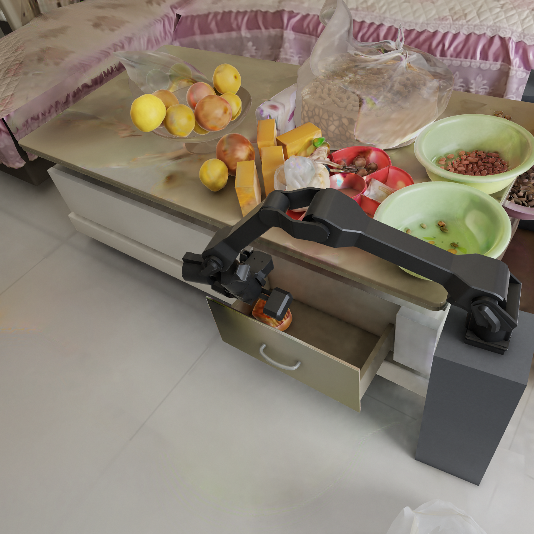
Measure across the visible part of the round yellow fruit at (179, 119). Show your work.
Actual span ≈ 7.5 cm
Edges: (174, 136), (184, 105)
Span in pixels = √((184 - 174)² + (136 - 105)²) = 33 px
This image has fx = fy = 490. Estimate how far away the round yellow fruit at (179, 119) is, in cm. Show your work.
Depth = focal length × actual span / span in pixels = 490 × 7.5 / 33 = 111.4 cm
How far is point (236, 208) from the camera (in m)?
1.129
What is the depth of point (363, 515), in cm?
106.9
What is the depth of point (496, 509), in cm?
103.8
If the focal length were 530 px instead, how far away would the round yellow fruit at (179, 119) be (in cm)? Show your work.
Depth = focal length × actual span / span in pixels = 530 × 7.5 / 33 = 120.5 cm
